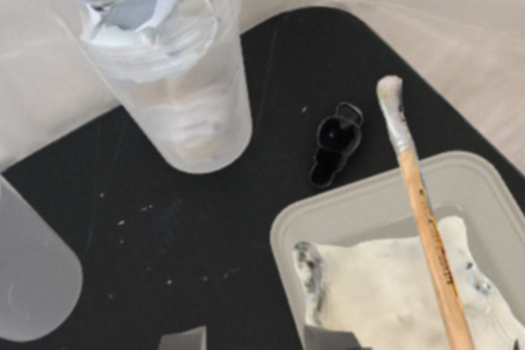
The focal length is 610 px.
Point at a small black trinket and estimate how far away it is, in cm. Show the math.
Position in the image: (338, 146)
Opposite edges: (309, 178), (357, 107)
Span in pixels = √((357 − 309)² + (178 − 107)²) = 86 px
Real span ≈ 5.1 cm
Depth = focal length × real span ÷ span in pixels = 610 × 5.1 ÷ 86 = 36.2 cm
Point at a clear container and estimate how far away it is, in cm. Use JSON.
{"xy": [208, 100], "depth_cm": 31.2}
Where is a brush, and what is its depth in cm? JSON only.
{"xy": [425, 222], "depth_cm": 28.7}
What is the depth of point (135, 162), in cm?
39.4
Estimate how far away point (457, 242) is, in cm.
32.3
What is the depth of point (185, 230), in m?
0.361
